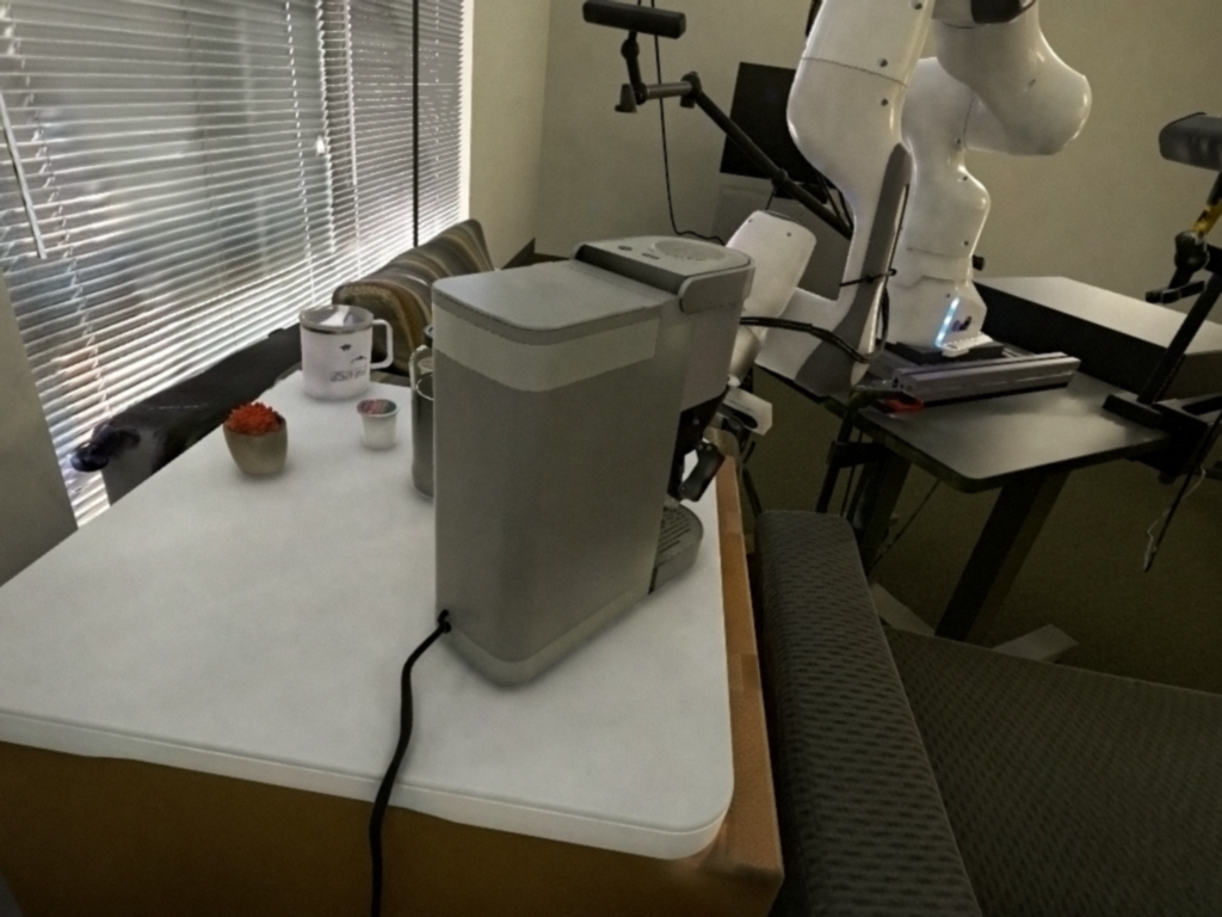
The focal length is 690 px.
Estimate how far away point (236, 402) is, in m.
1.298
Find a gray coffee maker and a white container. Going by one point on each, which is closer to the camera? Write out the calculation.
Gray coffee maker: pixel (554, 340), depth ≈ 40.6 cm
White container: pixel (335, 373), depth ≈ 90.4 cm
Depths: 40.6 < 90.4
Closer to the camera: gray coffee maker
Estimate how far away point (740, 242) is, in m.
0.700
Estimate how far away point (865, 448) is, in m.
1.004
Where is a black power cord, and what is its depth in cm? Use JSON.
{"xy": [396, 762], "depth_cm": 46.3}
